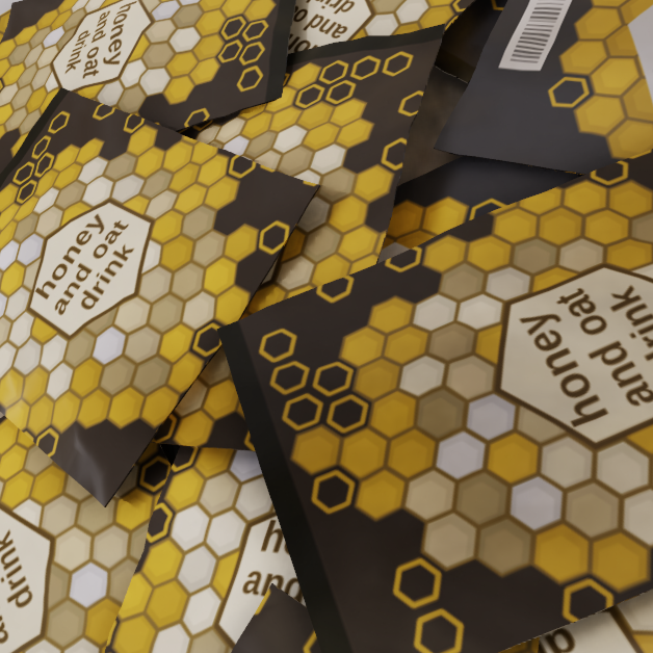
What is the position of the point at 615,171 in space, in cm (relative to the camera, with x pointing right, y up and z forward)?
(5.4, 2.9, 17.7)

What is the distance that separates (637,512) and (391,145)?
9.1 centimetres

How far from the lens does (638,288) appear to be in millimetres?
157

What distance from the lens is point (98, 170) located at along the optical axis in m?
0.225

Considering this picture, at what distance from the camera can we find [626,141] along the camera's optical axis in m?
0.186

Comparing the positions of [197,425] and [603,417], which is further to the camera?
[197,425]

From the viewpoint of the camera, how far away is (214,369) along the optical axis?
0.185 meters

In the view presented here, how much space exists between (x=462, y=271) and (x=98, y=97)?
12.6cm

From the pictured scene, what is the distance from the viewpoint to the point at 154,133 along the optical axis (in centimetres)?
22.4

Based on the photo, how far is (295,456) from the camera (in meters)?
0.156

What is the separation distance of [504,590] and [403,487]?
2.3 centimetres

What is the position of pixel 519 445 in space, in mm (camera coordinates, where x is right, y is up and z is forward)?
(30, -19, 146)

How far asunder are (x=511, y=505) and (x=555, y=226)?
57 mm

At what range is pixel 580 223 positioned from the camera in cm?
17.2

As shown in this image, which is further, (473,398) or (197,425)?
(197,425)

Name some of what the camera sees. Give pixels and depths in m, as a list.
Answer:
- packet (578, 384): 0.150 m

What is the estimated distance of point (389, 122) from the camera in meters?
0.198

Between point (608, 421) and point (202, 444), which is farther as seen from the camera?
point (202, 444)
